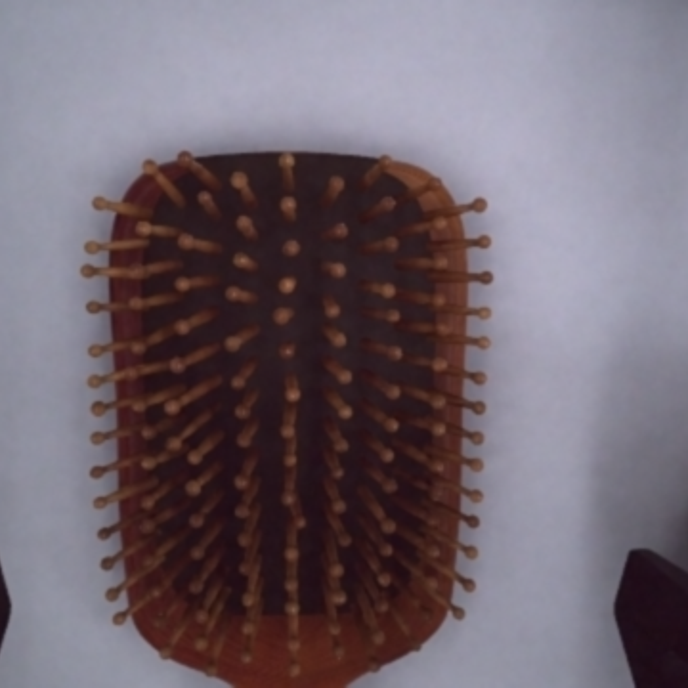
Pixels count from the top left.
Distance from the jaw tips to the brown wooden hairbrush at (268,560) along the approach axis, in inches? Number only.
1.5
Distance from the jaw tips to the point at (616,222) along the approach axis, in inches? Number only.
3.3
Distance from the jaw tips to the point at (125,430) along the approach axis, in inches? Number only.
1.7
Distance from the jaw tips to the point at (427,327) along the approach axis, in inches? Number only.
1.8
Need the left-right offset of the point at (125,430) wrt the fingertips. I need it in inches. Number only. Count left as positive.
1.6
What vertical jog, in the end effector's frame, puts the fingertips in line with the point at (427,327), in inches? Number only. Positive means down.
-0.9
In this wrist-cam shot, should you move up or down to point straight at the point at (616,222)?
up
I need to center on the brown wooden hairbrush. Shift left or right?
left
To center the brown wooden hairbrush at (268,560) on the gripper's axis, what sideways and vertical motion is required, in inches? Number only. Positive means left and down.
0.4, 1.3
